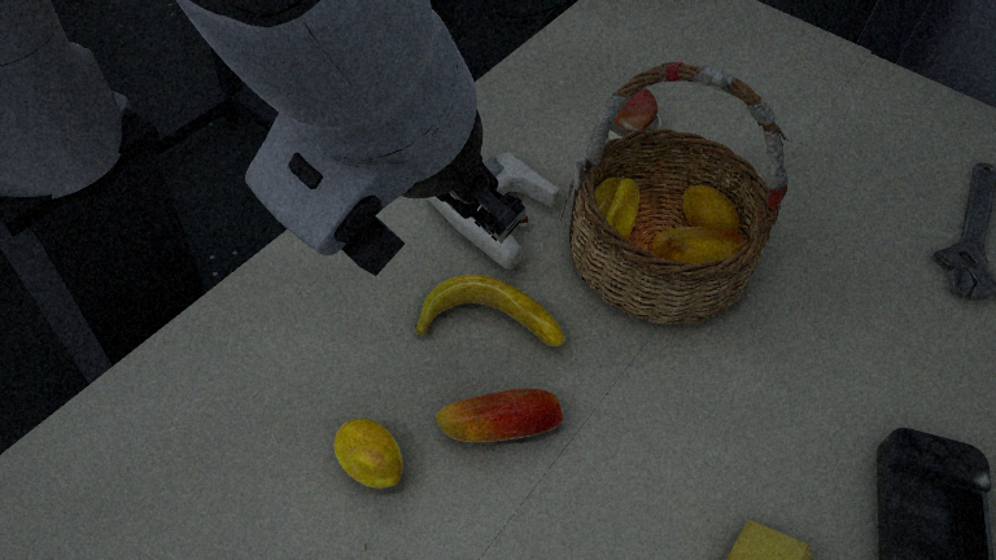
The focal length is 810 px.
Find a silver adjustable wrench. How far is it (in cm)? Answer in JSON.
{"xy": [965, 259], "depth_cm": 94.9}
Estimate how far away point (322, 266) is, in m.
0.888
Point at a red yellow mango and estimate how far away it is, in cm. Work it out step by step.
Location: (474, 427)
Edge pixels: (438, 424), (561, 407)
Span in pixels = sqrt((561 - 438)^2 + (424 - 407)^2) = 124 px
Physical span: about 11.7 cm
Depth = focal length * physical span / span in pixels = 810 * 11.7 / 124 = 76.4 cm
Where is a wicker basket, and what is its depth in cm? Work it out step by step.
Location: (659, 294)
Edge pixels: (586, 149), (770, 238)
Span in pixels = sqrt((770 - 586)^2 + (238 - 149)^2) = 204 px
Physical span: about 20.8 cm
Depth = focal length * physical span / span in pixels = 810 * 20.8 / 204 = 82.6 cm
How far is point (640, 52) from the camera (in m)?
1.160
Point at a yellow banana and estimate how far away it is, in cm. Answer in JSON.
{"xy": [507, 300], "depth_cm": 84.2}
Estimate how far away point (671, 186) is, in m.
0.973
